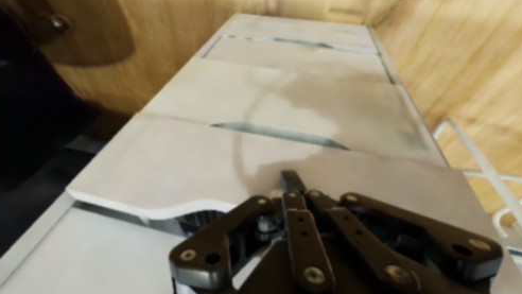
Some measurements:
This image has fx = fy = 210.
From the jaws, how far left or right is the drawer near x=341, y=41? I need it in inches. right by 6.9
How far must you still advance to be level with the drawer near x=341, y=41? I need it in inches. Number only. 13.1
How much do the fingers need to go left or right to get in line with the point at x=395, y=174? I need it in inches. right by 3.8
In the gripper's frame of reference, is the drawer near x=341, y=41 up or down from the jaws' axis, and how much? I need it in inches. up by 6.5
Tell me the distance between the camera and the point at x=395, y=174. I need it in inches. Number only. 7.2
